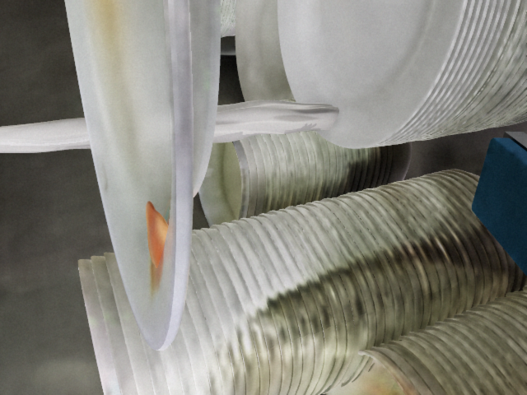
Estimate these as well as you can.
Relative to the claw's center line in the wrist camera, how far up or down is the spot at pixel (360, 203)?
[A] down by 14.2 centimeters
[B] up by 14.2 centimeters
[A] down by 14.2 centimeters

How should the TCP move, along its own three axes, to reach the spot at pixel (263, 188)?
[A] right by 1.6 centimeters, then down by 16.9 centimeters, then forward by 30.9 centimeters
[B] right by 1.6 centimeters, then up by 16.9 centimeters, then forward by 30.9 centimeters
[A] right by 1.6 centimeters, then down by 16.9 centimeters, then forward by 30.9 centimeters

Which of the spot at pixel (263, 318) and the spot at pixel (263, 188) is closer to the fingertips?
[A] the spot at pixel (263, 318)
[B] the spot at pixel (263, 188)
[A] the spot at pixel (263, 318)

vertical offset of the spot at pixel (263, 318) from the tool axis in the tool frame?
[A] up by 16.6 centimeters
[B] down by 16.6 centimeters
[B] down by 16.6 centimeters

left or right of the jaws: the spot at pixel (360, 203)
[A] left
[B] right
[B] right

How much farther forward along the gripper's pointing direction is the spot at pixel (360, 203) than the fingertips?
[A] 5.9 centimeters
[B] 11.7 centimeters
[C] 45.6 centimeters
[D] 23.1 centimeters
[D] 23.1 centimeters

